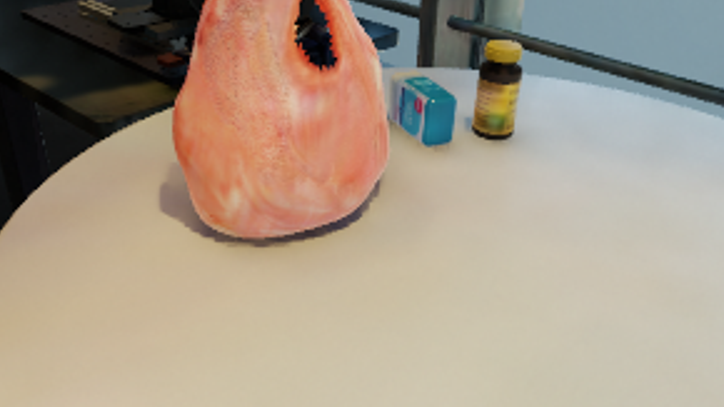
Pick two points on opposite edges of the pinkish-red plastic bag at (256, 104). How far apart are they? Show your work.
Actual span ≈ 19.7 cm
Opposite edges: (172, 126), (381, 73)
Span in pixels = sqrt((381 - 172)^2 + (126 - 73)^2) = 216 px
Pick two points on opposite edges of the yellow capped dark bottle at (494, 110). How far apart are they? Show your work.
Actual span ≈ 8.8 cm
Opposite edges: (490, 139), (502, 63)
Span in pixels = sqrt((502 - 490)^2 + (139 - 63)^2) = 77 px
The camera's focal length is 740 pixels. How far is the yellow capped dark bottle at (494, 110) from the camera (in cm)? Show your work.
Distance = focal length * actual span / span in pixels = 740 * 8.8 / 77 = 84.6 cm
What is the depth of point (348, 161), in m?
0.647
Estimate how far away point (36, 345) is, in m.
0.524
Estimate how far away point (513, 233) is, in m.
0.686
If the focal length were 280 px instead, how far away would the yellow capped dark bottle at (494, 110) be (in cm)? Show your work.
Distance = focal length * actual span / span in pixels = 280 * 8.8 / 77 = 32.0 cm
